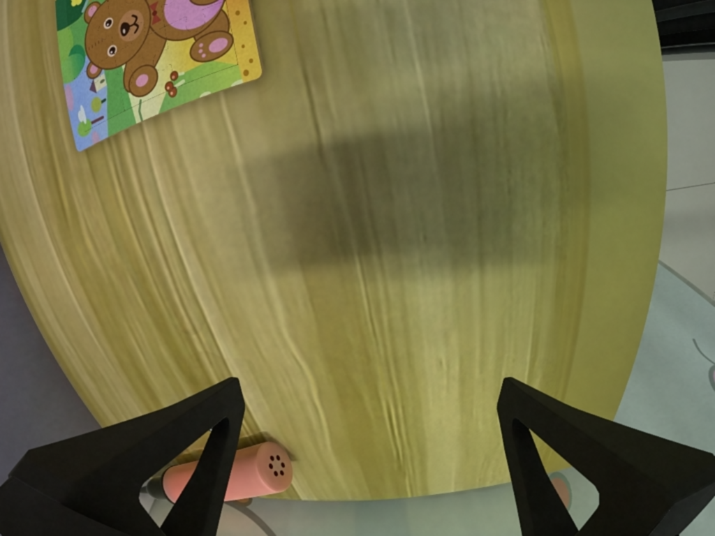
Camera-wise, pixel [290, 303] or the teddy bear puzzle board at [243, 34], which is closer?
The teddy bear puzzle board at [243, 34] sits closer.

Camera-wise, pixel [20, 238] or pixel [98, 29], which is closer?
Pixel [98, 29] sits closer.

Camera-wise, pixel [628, 373] or pixel [502, 142], which is closer?
Pixel [502, 142] sits closer.

Camera-wise, pixel [489, 154] or pixel [87, 222], which is closer?
Pixel [489, 154] sits closer.

For the log: distance between pixel [628, 373] and the teddy bear puzzle board at [243, 34]?
It comes to 15.2 inches.

